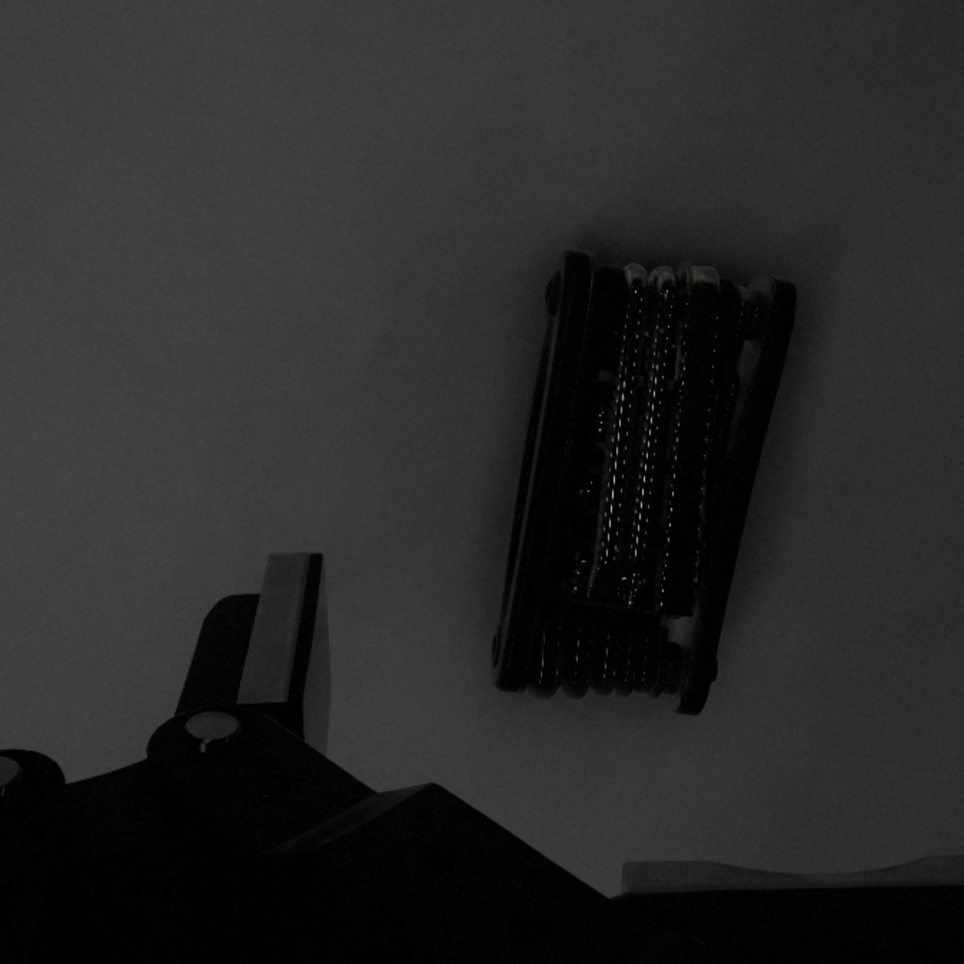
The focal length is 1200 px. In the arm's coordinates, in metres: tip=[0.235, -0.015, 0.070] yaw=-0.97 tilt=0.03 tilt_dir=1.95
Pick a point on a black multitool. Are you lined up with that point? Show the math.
Black multitool: at (654, 521)
Going straight down, the gripper lands at: (582, 438)
Error right in the picture: about 0.013 m
Error up in the picture: about -0.015 m
Picture right, in the arm's axes = (cos(yaw), sin(yaw)) = (cos(-0.97), sin(-0.97)) = (0.565, -0.825)
Picture up, in the arm's axes = (-sin(yaw), cos(yaw)) = (0.825, 0.565)
Move = error right * picture right + error up * picture up = 0.013 * (0.565, -0.825) + (-0.015) * (0.825, 0.565) = (-0.005, -0.019) m
Target = tip + move = (0.235, -0.015) + (-0.005, -0.019) = (0.230, -0.034) m
Length of the move = sqrt((-0.005)^2 + (-0.019)^2) = 0.01965 m
Lined up (within 0.02 m)? 0.01965 < 0.02, so yes
